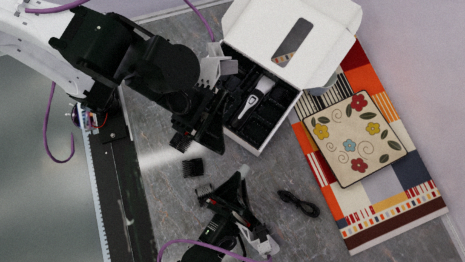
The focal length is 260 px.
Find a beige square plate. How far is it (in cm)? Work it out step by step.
Location: (352, 127)
Opposite edges: (334, 102), (375, 172)
Size in the image = sqrt((375 - 334)**2 + (172 - 102)**2) = 81 px
True size ~ 20.9 cm
Distance = focal length * true size / size in the image = 260 * 20.9 / 81 = 67.1 cm
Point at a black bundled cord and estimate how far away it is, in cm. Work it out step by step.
Location: (286, 196)
Opposite edges: (277, 193), (319, 214)
Size in the image = sqrt((319 - 277)**2 + (214 - 193)**2) = 47 px
True size ~ 11.6 cm
Distance = focal length * true size / size in the image = 260 * 11.6 / 47 = 64.2 cm
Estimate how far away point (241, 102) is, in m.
0.69
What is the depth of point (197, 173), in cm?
67.3
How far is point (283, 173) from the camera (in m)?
0.69
